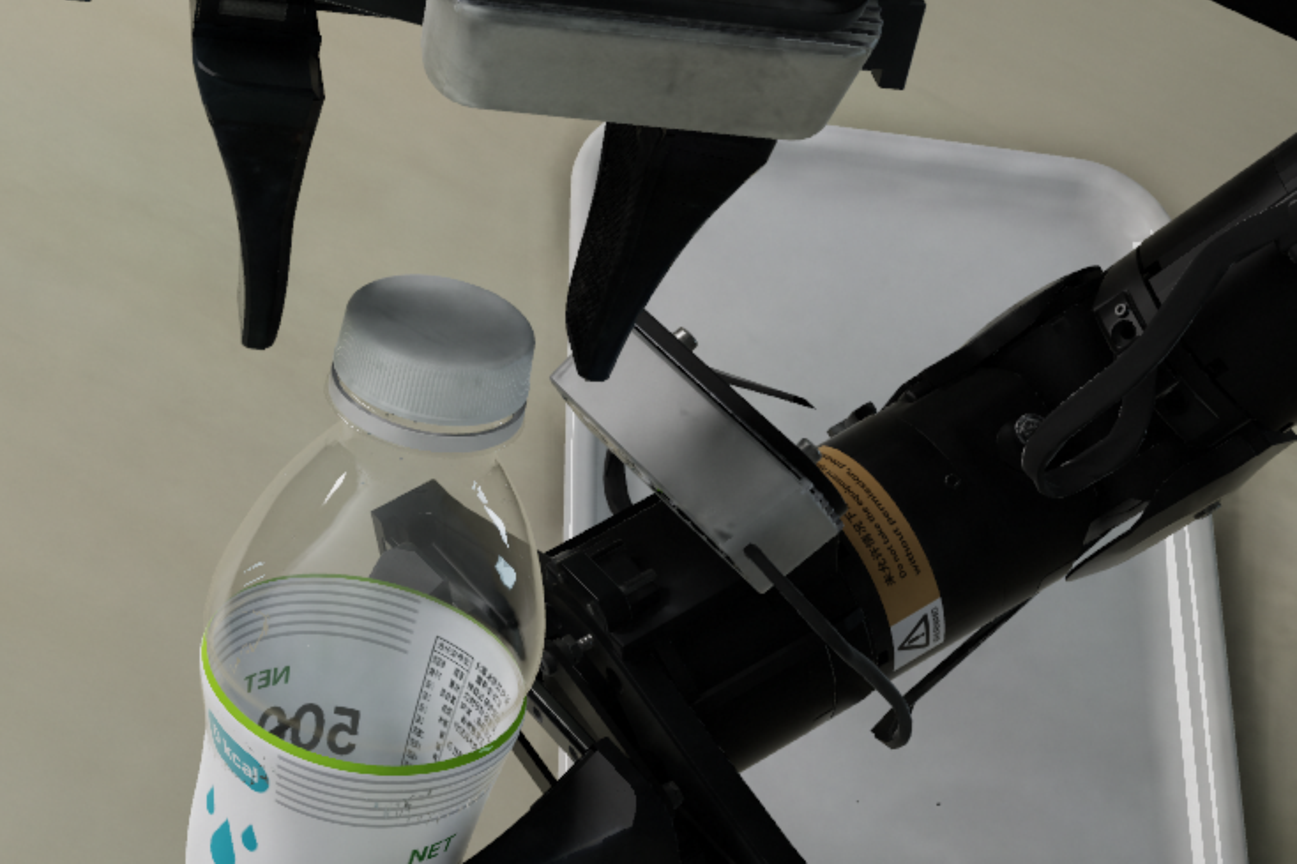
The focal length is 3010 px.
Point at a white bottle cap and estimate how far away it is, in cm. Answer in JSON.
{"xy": [400, 324], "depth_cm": 60.5}
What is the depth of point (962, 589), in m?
0.701
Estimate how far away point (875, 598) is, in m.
0.691
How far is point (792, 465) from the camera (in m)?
0.624
